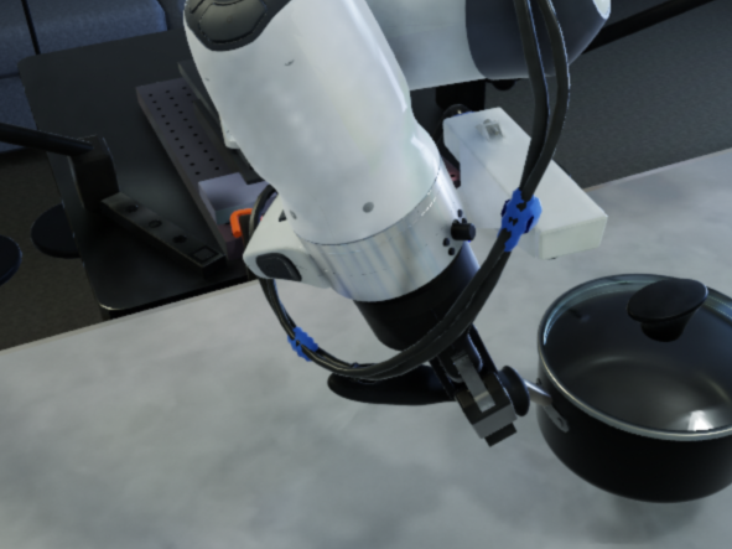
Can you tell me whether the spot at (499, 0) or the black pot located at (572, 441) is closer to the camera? the spot at (499, 0)
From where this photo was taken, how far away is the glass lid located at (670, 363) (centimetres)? 58.8 cm
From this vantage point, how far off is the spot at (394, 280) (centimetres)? 46.0 cm
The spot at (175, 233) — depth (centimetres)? 100.2 cm
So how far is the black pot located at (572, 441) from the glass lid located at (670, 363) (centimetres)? 8.6 cm
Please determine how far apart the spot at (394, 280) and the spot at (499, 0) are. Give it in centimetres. 14.7 cm
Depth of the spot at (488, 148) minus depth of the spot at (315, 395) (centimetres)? -25.8 cm
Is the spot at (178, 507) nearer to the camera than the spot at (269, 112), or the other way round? the spot at (269, 112)
